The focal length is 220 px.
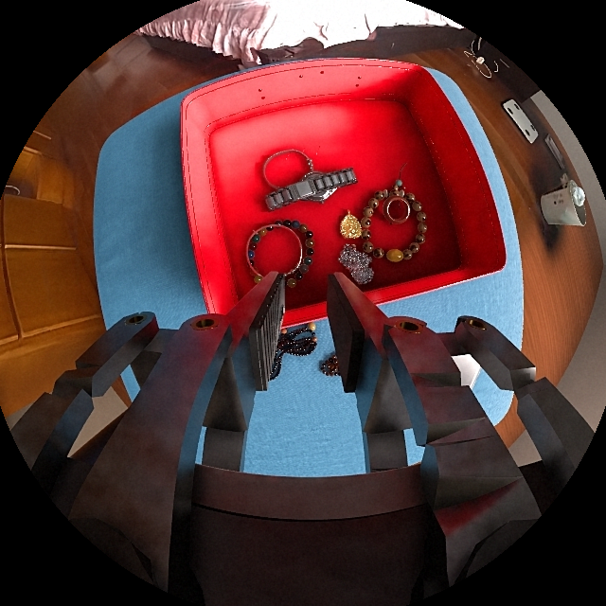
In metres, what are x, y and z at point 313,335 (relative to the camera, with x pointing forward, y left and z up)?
(0.209, -0.010, -0.031)

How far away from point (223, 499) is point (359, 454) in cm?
29.5

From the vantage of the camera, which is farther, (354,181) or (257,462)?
(257,462)

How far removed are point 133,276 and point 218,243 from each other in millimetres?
131

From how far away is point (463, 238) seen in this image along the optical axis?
0.615ft

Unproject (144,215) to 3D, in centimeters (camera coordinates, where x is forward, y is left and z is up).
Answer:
(20.0, 18.9, 10.4)

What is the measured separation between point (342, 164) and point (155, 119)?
0.27 m

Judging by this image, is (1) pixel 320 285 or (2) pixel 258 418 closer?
(1) pixel 320 285

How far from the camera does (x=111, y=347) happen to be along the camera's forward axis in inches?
1.15

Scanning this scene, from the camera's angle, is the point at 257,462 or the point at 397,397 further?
the point at 257,462

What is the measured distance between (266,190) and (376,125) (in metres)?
0.15

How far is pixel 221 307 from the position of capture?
6.44 inches

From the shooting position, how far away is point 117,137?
0.18 m

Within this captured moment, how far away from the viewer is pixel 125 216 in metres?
0.20

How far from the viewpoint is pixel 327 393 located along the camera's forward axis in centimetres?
22.2

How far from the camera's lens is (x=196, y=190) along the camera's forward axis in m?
0.15

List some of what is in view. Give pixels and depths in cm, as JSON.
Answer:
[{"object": "silver wristwatch", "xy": [302, 190], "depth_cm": 17.9}, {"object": "gold pendant", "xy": [347, 227], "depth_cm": 19.5}, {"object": "tan bead bracelet", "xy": [396, 255], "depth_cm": 18.9}, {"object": "dark bead necklace", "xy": [282, 344], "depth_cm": 20.9}, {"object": "red brown ring", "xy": [384, 208], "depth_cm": 18.4}, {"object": "tangled necklace", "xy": [357, 263], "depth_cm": 19.7}]

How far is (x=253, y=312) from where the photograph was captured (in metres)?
0.06
